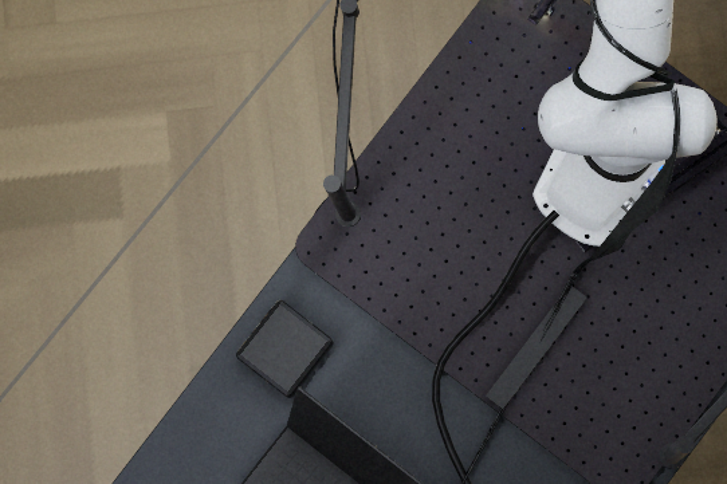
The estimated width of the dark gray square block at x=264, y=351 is 0.4 ft.
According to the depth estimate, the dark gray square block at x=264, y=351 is 15.2 ft from the camera.
